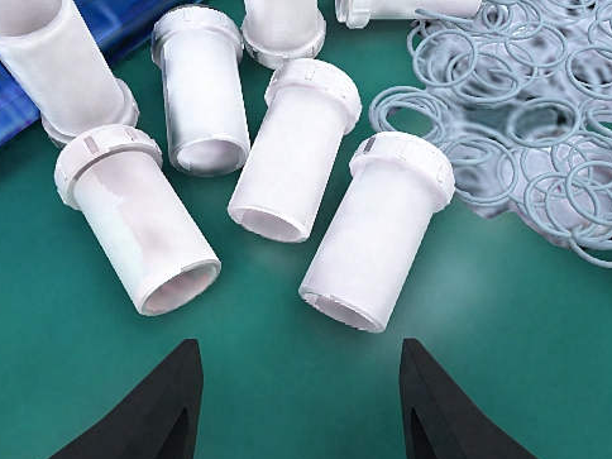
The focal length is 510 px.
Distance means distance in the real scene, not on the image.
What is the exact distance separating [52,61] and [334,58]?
0.096 meters

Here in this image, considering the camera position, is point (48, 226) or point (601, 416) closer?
point (601, 416)

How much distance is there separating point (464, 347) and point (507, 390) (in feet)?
0.049

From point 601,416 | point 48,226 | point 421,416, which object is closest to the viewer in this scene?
point 421,416

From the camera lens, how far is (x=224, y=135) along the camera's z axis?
0.480 ft

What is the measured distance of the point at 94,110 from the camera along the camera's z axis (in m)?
0.156

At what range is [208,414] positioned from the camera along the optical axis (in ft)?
0.448

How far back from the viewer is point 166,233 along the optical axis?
0.132 metres

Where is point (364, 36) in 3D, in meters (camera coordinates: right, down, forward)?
(0.023, -0.074, 0.192)

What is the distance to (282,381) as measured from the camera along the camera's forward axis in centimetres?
13.9

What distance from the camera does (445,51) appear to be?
183mm

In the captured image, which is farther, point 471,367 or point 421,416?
point 471,367

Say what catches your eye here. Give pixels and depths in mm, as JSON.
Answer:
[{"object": "white fitting", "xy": [363, 277], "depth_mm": 124}]

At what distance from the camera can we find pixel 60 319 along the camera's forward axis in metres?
0.149

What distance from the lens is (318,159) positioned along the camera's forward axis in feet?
0.469

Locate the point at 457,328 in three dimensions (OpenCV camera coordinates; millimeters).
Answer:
(43, 28, 143)

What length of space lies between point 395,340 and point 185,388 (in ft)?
0.202
